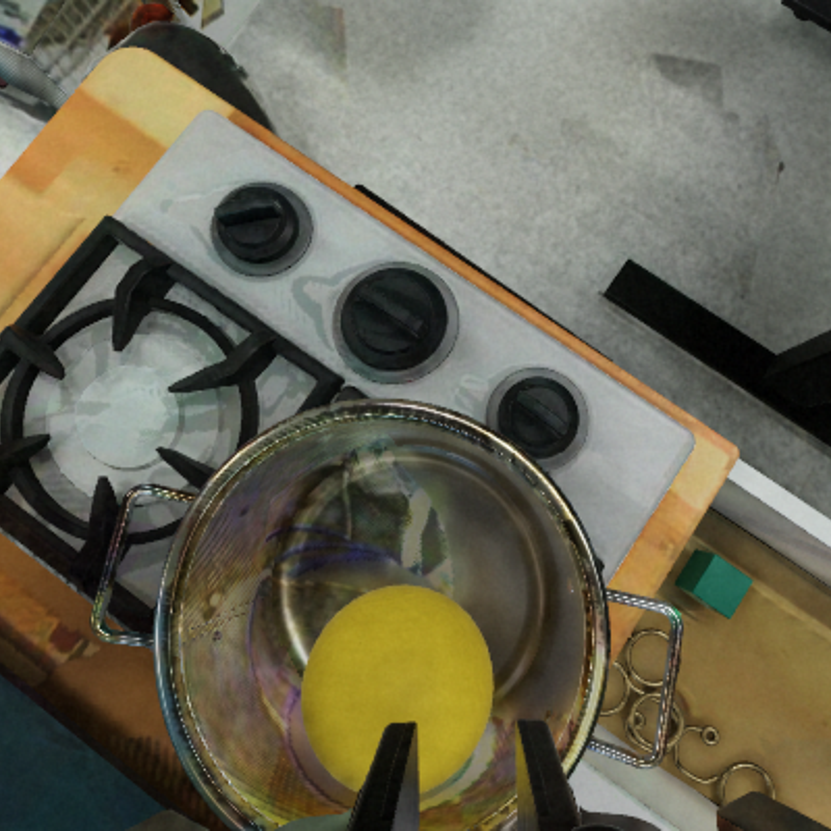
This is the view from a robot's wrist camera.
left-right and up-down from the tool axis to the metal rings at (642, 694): 10.3 centimetres right, then 6.8 centimetres down
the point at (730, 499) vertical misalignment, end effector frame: 5.1 centimetres up
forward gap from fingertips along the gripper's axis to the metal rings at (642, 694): 22.7 centimetres
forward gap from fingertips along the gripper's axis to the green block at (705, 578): 20.2 centimetres
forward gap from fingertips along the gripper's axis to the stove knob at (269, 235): 11.1 centimetres
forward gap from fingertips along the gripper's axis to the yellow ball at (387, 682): 4.0 centimetres
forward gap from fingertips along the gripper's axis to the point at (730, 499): 18.3 centimetres
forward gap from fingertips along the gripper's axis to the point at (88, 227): 13.8 centimetres
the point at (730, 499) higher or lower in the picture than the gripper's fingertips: higher
